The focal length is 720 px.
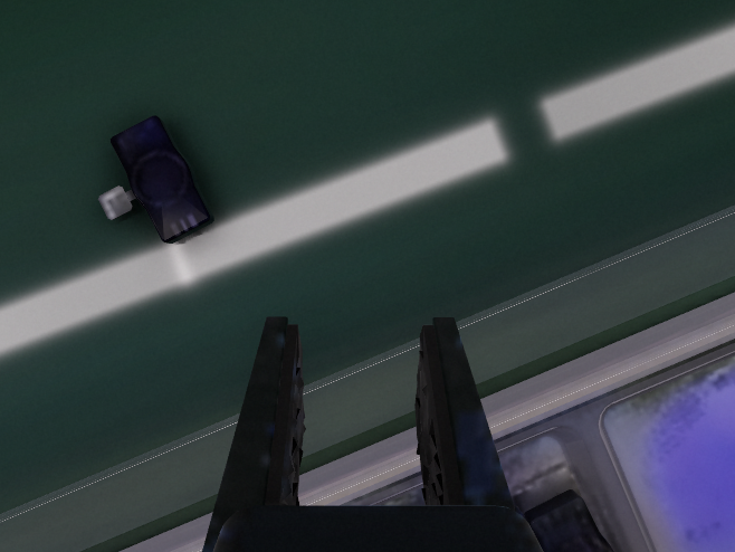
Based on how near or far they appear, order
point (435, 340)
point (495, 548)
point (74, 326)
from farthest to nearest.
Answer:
point (74, 326), point (435, 340), point (495, 548)

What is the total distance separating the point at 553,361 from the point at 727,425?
47 mm

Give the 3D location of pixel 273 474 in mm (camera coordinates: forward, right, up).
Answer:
(102, -13, -28)

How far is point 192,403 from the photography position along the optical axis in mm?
206

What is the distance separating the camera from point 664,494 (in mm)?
190

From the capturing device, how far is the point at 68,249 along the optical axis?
0.673 feet

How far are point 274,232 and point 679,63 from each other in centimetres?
12.7

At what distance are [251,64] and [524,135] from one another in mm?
81

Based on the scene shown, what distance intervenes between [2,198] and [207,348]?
73 millimetres

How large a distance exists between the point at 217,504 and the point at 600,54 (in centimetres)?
17.2

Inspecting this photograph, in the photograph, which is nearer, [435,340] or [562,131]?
[435,340]

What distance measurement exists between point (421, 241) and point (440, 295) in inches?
0.65

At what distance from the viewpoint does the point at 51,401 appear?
0.205 metres

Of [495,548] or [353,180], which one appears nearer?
[495,548]

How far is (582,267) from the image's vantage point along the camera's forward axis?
0.210 meters

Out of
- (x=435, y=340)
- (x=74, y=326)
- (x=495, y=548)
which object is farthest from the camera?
(x=74, y=326)

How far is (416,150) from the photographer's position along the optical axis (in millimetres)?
209

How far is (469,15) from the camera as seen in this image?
0.687 ft

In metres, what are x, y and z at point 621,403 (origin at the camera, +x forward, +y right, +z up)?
(0.190, 0.066, -0.033)

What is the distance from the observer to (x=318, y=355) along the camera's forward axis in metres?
0.207

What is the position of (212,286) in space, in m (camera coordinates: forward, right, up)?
(0.207, -0.045, -0.003)

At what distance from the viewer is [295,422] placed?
0.116m

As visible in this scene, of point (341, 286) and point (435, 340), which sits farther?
point (341, 286)
